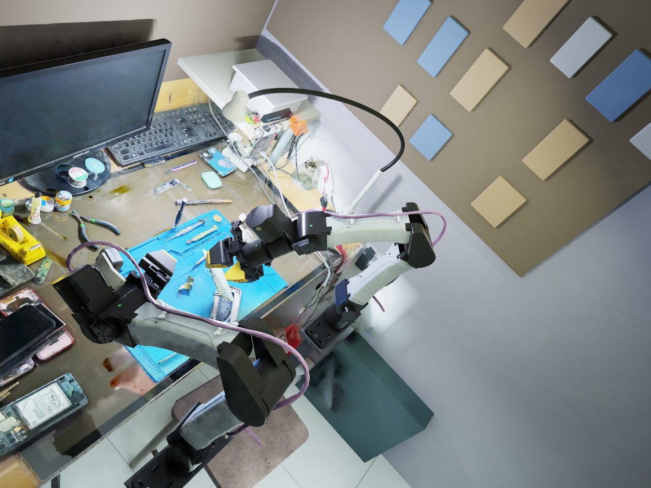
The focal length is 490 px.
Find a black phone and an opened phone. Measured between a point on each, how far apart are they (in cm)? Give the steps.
Black phone: at (20, 325), depth: about 93.2 cm
Opened phone: at (25, 413), depth: about 87.0 cm
Offset across the image: about 15.2 cm
Depth offset = 93.2 - 87.0 = 6.2 cm
Total distance = sqrt(offset across the image^2 + depth offset^2) = sqrt(15.2^2 + 6.2^2) = 16.4 cm
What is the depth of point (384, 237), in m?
1.069
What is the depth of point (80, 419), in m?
0.926
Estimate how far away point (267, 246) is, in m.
1.078
